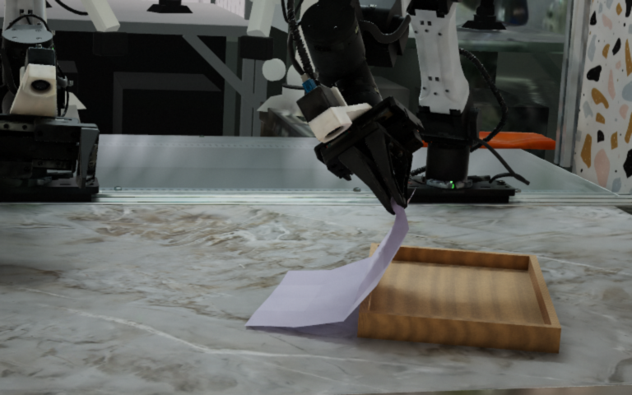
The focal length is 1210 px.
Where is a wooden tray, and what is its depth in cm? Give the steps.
Position in the image: (425, 333)
Edges: (366, 324), (560, 339)
Span in pixels = √((560 − 366)² + (339 − 324)²) = 195 px
Real span ≈ 18.2 cm
Depth = focal length × real span ÷ span in pixels = 1210 × 18.2 ÷ 195 = 112.9 cm
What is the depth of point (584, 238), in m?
1.596
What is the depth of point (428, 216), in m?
1.675
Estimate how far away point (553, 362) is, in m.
1.112
